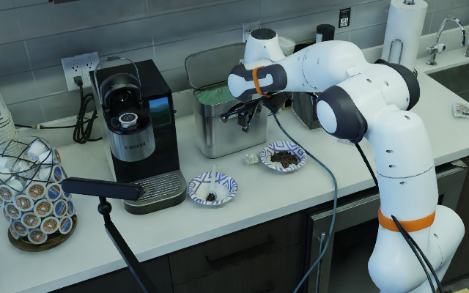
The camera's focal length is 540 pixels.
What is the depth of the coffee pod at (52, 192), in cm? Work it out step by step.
Actual span ≈ 4.9 cm
Opposite edges: (50, 201), (55, 183)
Span in the image = √((55 − 50)² + (201 − 183)²) = 19 px
Distance from the camera = focal length × actual span / span in the image = 540 × 4.9 / 19 = 139.3 cm
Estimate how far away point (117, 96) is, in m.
1.468
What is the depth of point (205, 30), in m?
1.885
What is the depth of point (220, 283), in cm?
171.4
